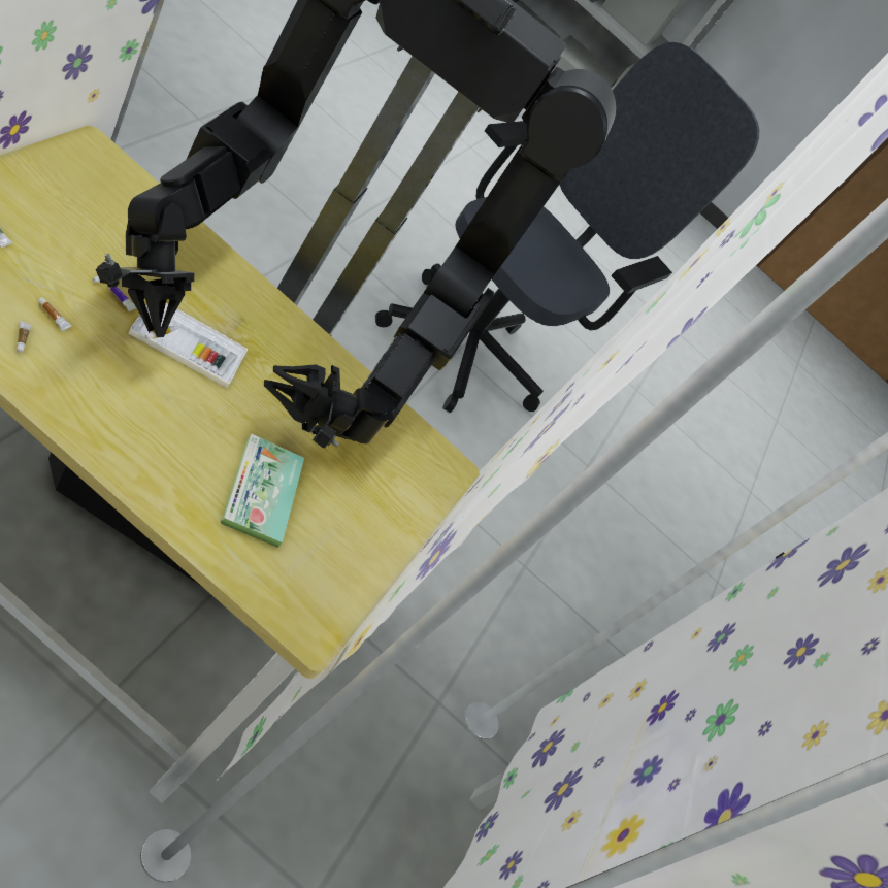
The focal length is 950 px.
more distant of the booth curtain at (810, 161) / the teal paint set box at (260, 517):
the teal paint set box
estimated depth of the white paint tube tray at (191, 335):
1.64 m
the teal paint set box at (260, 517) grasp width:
0.10 m
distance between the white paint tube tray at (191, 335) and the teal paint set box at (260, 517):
0.38 m
